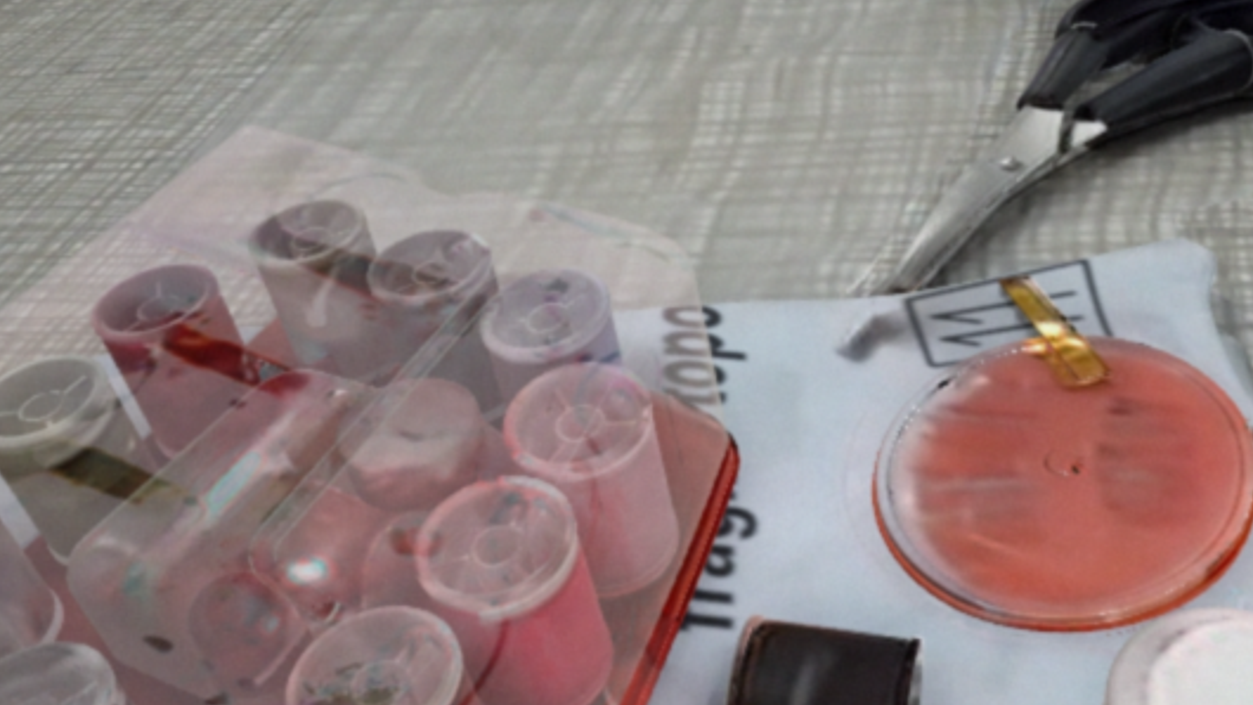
What's the minimum gripper opening that fits around the red disc at 968,471? Reply in plain English. 63 millimeters
Please tell me the depth of the red disc at 968,471 as seen from the camera. Reply in plain English. Looks like 225 millimeters.
